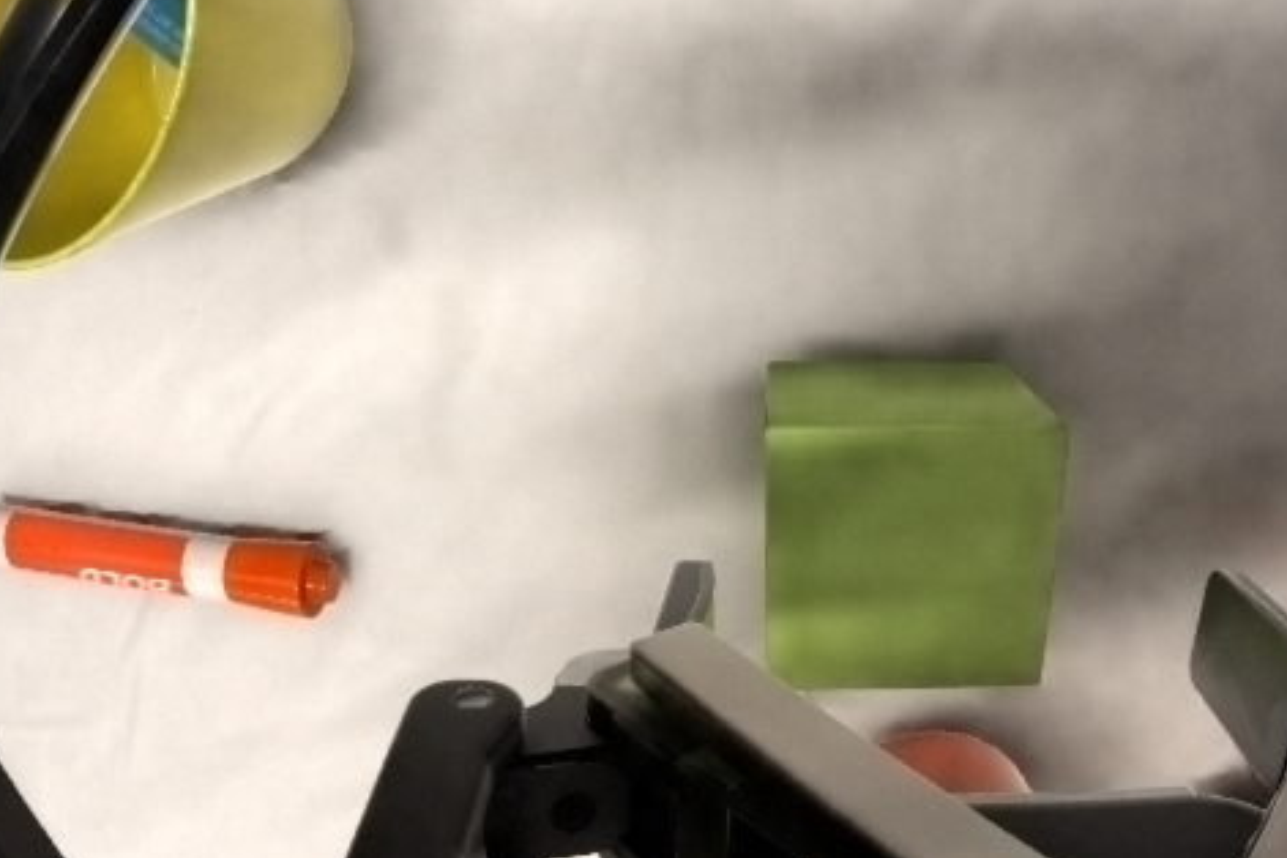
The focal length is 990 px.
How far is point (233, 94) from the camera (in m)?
0.135
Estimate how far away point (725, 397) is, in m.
0.221
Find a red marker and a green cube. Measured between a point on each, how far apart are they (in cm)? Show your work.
Red marker: at (184, 550), depth: about 21.5 cm
Green cube: at (900, 465), depth: about 17.1 cm
Difference in the image plane: about 17.3 cm
Depth difference = 21.5 - 17.1 = 4.4 cm
Distance = sqrt(difference in the image plane^2 + depth difference^2) = sqrt(17.3^2 + 4.4^2) = 17.9 cm
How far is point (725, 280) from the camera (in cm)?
21.2
